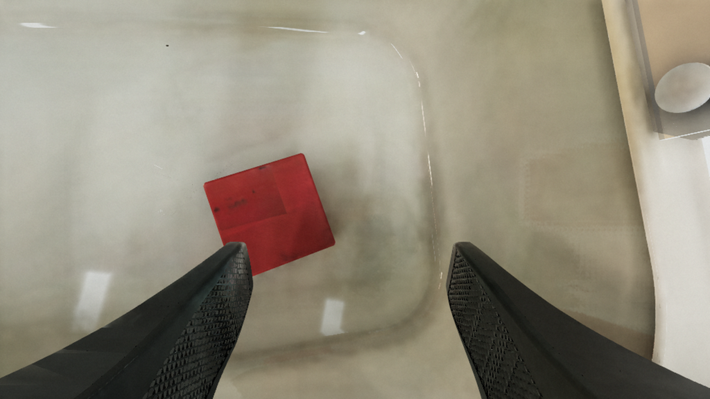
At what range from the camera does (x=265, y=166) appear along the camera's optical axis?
5.73 inches

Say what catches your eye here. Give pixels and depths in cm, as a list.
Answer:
- red block (293, 231): 14.5 cm

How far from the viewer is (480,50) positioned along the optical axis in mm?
155

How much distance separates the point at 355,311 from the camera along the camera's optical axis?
19.4 centimetres

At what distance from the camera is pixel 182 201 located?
0.183m

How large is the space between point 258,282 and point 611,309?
0.170 m

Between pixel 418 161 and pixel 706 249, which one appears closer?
pixel 706 249

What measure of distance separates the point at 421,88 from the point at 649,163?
0.503 ft

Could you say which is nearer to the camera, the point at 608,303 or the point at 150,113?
the point at 608,303

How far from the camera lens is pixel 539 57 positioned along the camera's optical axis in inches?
4.81

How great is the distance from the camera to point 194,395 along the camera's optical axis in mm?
73

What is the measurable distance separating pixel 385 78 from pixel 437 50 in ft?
0.132

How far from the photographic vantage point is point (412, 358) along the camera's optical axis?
0.169 m

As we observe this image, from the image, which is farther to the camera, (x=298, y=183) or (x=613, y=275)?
(x=298, y=183)

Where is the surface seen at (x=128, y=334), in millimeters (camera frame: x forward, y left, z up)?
(60, 46, -27)

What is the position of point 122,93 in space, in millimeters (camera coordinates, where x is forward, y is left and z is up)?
(184, 143, 65)

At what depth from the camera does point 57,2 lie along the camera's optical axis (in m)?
0.172

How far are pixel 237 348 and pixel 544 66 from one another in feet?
0.702
